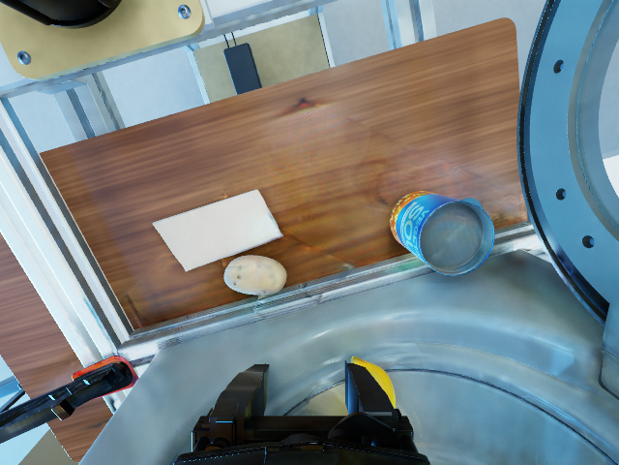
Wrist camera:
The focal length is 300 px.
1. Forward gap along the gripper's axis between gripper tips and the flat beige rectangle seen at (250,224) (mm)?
Projected onto the approach axis, the distance from the fingertips to the flat beige rectangle seen at (250,224) comes to 137 millimetres.
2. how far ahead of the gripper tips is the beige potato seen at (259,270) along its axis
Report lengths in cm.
Projected onto the approach axis, the distance from the fingertips to the beige potato seen at (259,270) comes to 12.2 centimetres.
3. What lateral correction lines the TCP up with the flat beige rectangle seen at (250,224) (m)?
The TCP must translate sideways to align with the flat beige rectangle seen at (250,224), by 0.061 metres left.
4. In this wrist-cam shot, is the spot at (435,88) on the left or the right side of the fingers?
With respect to the fingers, the spot at (435,88) is located on the right.
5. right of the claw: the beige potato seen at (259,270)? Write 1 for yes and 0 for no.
0
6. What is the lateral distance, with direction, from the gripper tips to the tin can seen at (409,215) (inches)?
To be in line with the tin can seen at (409,215), the fingertips should slide 3.6 inches right.
